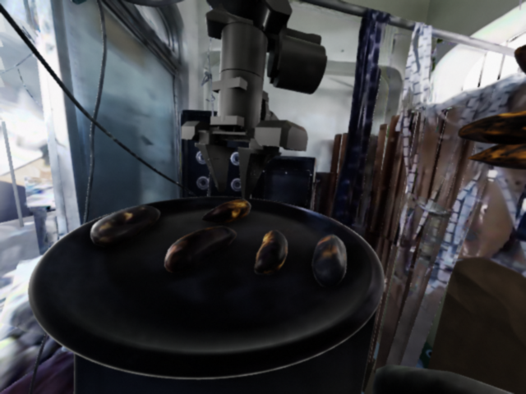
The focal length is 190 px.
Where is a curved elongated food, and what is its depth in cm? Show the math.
Pixel: (265, 264)
Opposite edges: (259, 249), (285, 259)
Size in pixels = √((285 − 259)² + (259 − 249)²) = 28 px
Real size ≈ 2.3 cm
Distance from the camera = focal length × real size / size in pixels = 190 × 2.3 / 28 = 15.6 cm
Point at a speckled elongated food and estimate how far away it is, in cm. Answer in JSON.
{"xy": [230, 215], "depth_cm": 26.0}
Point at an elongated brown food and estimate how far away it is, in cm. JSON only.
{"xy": [191, 244], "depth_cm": 15.2}
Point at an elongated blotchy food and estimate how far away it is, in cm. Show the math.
Pixel: (329, 257)
Opposite edges: (312, 261), (346, 261)
Size in pixels = 346 − 312 = 34 px
Real size ≈ 2.8 cm
Distance from the camera = focal length × real size / size in pixels = 190 × 2.8 / 34 = 15.6 cm
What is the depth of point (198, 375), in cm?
7.1
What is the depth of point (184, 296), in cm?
12.6
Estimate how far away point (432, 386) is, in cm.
22.4
